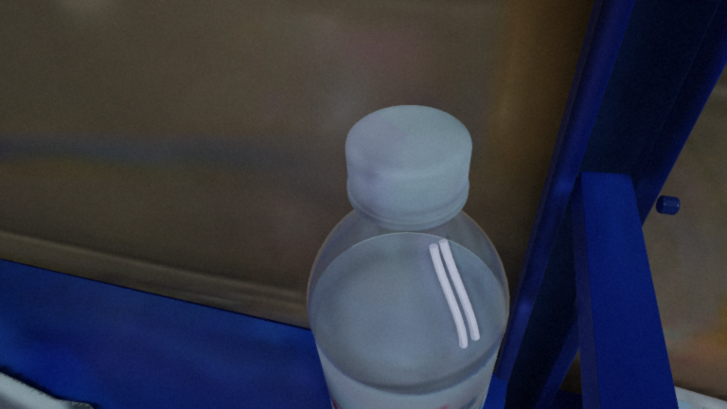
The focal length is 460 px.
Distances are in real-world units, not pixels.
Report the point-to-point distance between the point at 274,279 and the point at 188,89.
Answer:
14.5 cm
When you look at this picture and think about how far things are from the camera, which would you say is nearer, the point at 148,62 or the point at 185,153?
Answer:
the point at 148,62
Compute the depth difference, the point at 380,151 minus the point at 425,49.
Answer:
-6.6 cm
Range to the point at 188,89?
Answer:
22.5 cm
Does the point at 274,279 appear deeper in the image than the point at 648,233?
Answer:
yes
